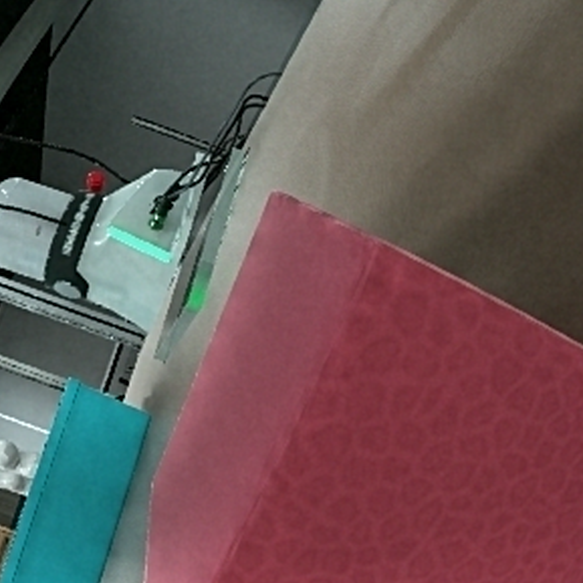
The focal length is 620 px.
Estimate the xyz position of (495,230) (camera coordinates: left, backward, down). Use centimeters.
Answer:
(-5.0, -14.5, -1.5)

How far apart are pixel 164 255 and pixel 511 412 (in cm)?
62.2

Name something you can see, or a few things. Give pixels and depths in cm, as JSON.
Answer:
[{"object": "turquoise bin", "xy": [73, 479], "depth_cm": 60.6}]

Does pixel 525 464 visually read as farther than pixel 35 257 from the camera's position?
No

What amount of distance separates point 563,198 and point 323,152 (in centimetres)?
23.2

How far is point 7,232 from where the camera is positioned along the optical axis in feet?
2.06

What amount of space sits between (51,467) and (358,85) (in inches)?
19.76

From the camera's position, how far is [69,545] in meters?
0.58

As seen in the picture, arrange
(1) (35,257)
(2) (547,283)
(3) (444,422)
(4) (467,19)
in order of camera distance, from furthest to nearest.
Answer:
1. (1) (35,257)
2. (4) (467,19)
3. (2) (547,283)
4. (3) (444,422)

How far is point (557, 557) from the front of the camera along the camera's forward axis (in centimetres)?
6.2

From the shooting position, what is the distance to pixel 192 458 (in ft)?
0.28

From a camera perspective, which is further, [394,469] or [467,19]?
[467,19]

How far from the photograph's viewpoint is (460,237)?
0.16m

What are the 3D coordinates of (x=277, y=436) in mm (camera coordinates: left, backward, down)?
(1, -53, 13)

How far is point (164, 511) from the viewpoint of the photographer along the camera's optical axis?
0.09 metres

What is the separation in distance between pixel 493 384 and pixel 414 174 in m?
0.16

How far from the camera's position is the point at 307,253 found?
0.219 ft

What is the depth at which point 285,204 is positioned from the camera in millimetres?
88
